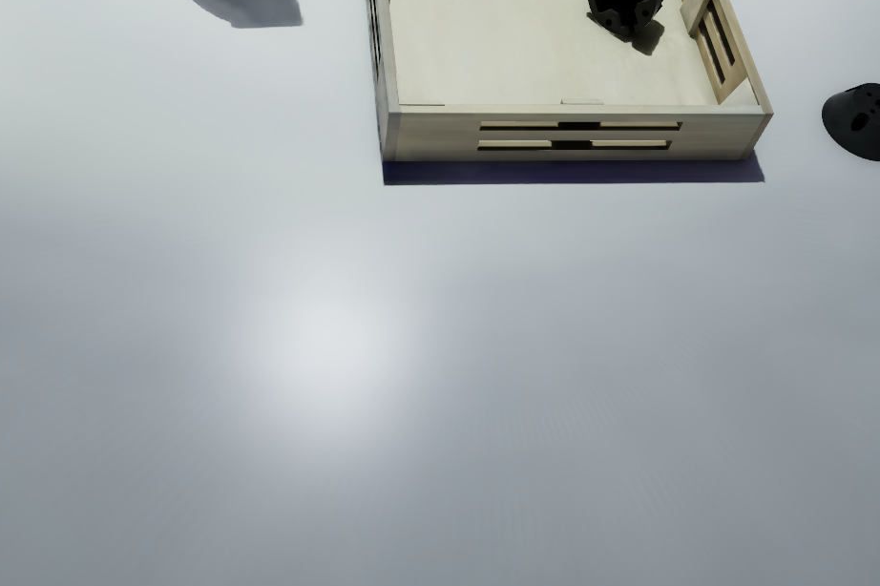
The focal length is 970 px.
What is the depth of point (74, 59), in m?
0.72
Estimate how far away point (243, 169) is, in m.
0.68
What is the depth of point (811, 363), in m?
0.65
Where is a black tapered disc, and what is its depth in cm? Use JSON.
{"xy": [875, 130], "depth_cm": 75.0}
